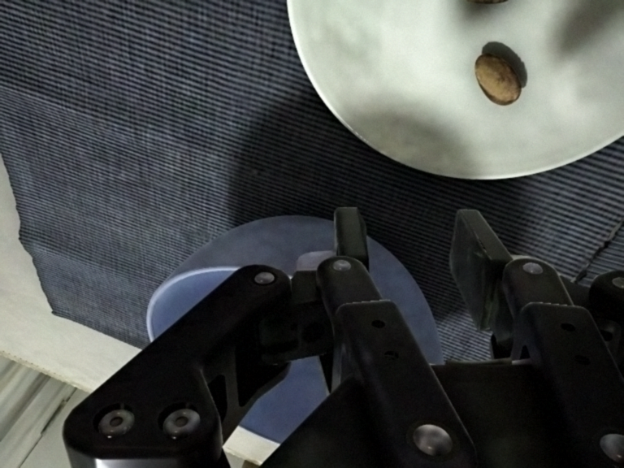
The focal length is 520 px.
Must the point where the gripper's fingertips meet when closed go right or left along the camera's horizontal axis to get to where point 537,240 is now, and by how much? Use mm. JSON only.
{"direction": "right", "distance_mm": 76}

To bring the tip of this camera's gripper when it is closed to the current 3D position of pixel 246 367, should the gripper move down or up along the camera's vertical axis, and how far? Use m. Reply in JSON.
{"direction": "down", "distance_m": 0.032}

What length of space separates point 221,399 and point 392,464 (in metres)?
0.05

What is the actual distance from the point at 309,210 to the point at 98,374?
13.66 inches

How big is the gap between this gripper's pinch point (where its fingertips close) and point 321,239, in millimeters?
57

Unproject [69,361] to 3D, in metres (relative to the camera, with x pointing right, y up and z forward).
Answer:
(-0.238, -0.125, 0.509)

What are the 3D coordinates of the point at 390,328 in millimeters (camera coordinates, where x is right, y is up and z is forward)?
(14, -17, 94)

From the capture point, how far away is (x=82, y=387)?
544 millimetres

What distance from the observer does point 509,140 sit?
0.678ft

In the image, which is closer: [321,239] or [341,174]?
[321,239]

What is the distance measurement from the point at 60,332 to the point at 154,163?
266 mm

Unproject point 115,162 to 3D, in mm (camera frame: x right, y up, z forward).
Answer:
(-112, 41, 297)

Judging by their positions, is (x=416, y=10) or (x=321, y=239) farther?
(x=321, y=239)

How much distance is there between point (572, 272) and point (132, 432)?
0.23m

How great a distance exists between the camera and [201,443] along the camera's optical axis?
76 millimetres

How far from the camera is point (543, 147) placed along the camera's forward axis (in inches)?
7.95

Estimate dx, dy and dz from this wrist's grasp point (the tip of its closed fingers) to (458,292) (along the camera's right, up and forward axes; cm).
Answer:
(5.0, -3.2, 11.2)

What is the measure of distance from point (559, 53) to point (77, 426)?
0.612 feet

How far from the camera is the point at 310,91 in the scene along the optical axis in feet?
0.75

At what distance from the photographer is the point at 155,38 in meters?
0.23

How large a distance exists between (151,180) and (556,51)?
21.5cm

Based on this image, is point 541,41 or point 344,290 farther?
point 541,41

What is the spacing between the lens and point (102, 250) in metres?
0.36

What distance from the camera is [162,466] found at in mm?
75

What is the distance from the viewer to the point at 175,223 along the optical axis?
0.32m

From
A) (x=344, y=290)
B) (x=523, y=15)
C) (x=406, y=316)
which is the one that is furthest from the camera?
(x=406, y=316)

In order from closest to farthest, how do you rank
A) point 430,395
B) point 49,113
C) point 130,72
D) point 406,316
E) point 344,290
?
point 430,395, point 344,290, point 406,316, point 130,72, point 49,113
